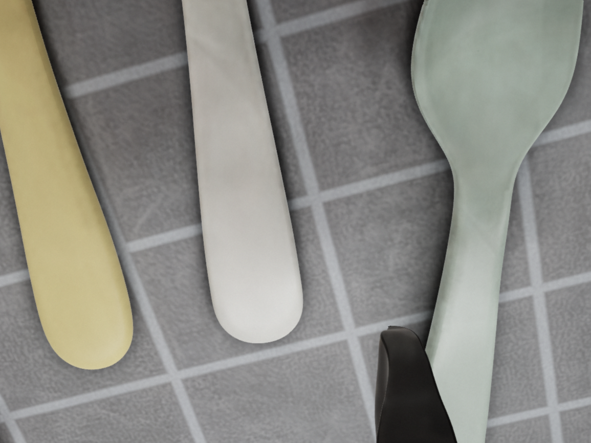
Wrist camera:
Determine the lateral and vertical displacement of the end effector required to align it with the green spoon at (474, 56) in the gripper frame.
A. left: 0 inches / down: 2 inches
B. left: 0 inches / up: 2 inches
B.
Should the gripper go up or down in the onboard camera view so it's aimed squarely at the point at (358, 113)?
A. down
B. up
B.
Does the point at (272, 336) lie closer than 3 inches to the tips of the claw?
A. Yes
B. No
A.
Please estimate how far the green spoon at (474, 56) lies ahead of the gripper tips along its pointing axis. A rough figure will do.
1 inch.
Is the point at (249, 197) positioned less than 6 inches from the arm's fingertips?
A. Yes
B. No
A.
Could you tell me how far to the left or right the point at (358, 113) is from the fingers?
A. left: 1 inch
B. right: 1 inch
A.
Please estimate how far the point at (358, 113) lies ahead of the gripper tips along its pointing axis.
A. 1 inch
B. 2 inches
A.
